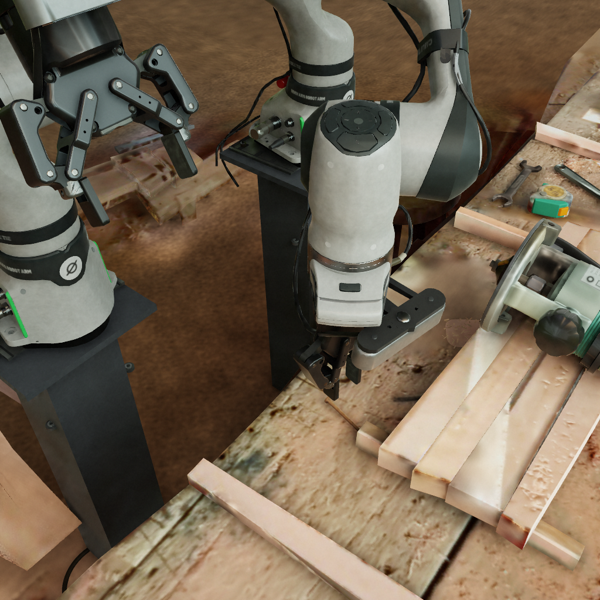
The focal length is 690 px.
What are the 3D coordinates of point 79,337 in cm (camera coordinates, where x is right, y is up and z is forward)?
(-31.0, -5.3, 97.4)

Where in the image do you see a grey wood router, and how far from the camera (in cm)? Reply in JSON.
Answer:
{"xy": [563, 268], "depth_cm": 88.3}

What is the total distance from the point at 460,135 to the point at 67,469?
2.979ft

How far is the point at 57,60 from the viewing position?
484 mm

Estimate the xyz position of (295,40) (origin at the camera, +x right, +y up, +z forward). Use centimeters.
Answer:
(-0.9, 44.5, 118.9)

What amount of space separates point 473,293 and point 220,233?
141.8cm

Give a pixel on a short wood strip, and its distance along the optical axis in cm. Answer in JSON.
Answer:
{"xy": [555, 544], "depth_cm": 73.0}

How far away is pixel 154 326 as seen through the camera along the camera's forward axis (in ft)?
6.75

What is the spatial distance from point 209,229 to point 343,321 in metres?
1.77

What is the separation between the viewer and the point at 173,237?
2.38m

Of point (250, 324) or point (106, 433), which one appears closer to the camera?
point (106, 433)

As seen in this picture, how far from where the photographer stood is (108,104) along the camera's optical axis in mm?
524

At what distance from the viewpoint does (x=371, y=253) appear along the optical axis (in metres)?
0.67

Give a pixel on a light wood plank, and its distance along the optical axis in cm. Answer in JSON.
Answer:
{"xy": [442, 455], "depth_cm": 77.3}

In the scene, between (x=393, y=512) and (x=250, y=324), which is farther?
(x=250, y=324)

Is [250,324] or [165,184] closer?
[250,324]

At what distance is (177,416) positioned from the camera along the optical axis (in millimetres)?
1792

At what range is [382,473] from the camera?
827 mm

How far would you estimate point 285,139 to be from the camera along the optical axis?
1.30m

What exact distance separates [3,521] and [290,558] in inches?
31.47
